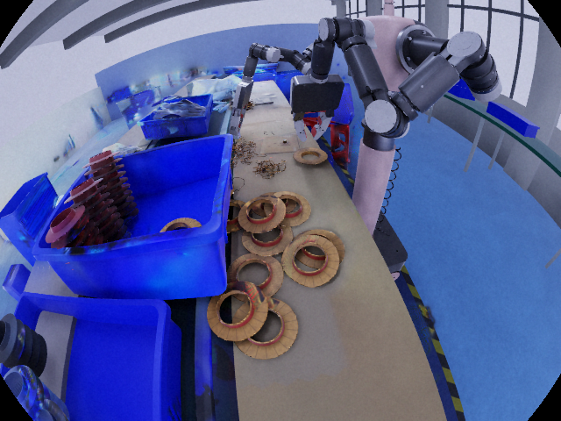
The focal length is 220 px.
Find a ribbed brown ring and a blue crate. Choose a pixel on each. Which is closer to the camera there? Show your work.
Ribbed brown ring: at (321, 153), depth ~ 84.8 cm
Blue crate: at (163, 125), depth ~ 111.3 cm
Comparison: 84.8 < 111.3
Answer: ribbed brown ring
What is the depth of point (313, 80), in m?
0.512
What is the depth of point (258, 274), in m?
0.494
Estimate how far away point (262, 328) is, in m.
0.399
